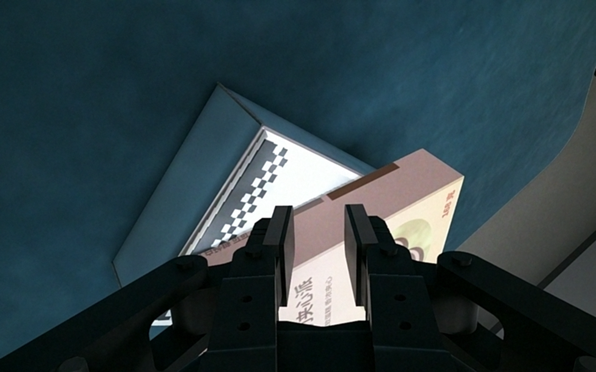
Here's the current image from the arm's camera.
<question>lateral/vertical alignment correction for the point at (342,6)
(Unit: cm)</question>
<answer>1.2 to the right; 9.0 up</answer>
<question>Sighting down the gripper, is the point at (91,44) within 5cm of that line? Yes or no?</question>
<answer>No.</answer>
<question>How far left or right should I steer the arm to line up with the point at (234,206)? (Unit: cm)</question>
<answer>4.0 to the left</answer>
<question>Approach-axis distance from fingertips to the point at (342,6), please. (Unit: cm) Just the number.</question>
<answer>10.3</answer>
<question>Give me the depth of the point at (234,206). (Unit: cm) Just the number.</question>
<answer>19.1</answer>
<question>Let me know the depth of the point at (91,44). (Unit: cm) Just the number.</question>
<answer>16.6</answer>
